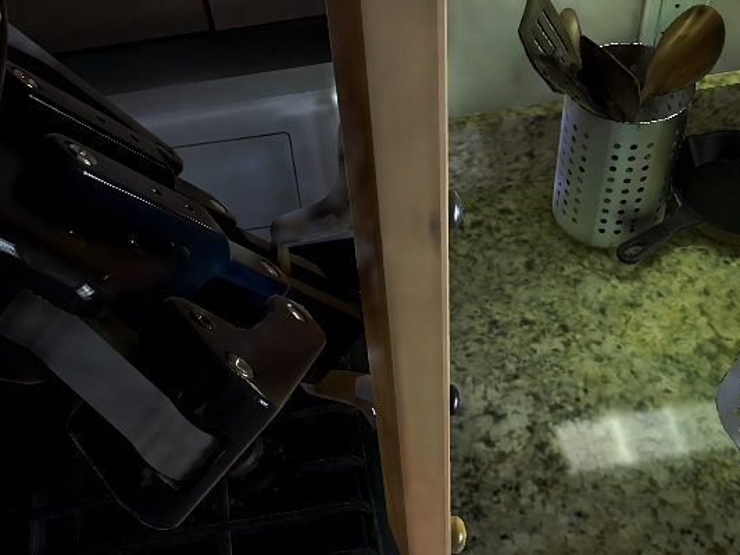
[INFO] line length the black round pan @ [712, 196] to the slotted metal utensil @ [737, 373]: 47.4 cm
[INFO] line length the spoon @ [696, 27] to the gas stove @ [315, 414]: 51.6 cm
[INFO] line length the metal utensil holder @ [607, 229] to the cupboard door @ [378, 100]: 88.5 cm
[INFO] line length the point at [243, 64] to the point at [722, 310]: 66.1 cm
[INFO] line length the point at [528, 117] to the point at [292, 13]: 62.7 cm
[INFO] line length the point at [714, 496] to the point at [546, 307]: 24.6 cm
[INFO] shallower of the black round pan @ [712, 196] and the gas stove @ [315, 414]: the gas stove
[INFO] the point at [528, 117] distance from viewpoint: 102.5 cm
